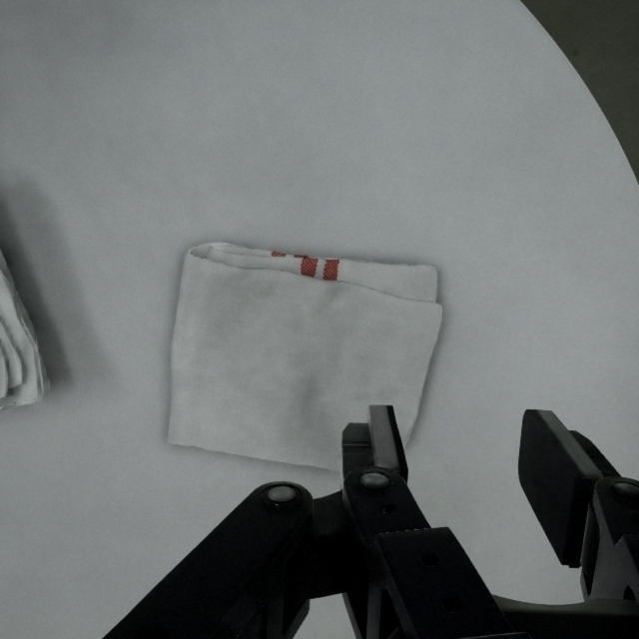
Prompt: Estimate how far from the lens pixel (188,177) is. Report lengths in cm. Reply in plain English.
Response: Pixel (188,177) has a depth from the camera of 37.2 centimeters.

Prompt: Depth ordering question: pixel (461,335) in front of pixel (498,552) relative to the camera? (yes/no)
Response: Yes

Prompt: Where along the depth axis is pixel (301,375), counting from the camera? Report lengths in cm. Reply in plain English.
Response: In this image, the depth of pixel (301,375) is roughly 41.5 centimeters.

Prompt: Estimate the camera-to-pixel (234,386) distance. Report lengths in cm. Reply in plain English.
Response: In this image, the depth of pixel (234,386) is roughly 41.4 centimeters.

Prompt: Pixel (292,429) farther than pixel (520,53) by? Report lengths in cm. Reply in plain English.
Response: Relative to pixel (520,53), pixel (292,429) is further back by 6.8 centimeters.

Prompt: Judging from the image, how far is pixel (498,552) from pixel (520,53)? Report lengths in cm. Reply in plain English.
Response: The distance from pixel (498,552) to pixel (520,53) is 36.7 centimeters.

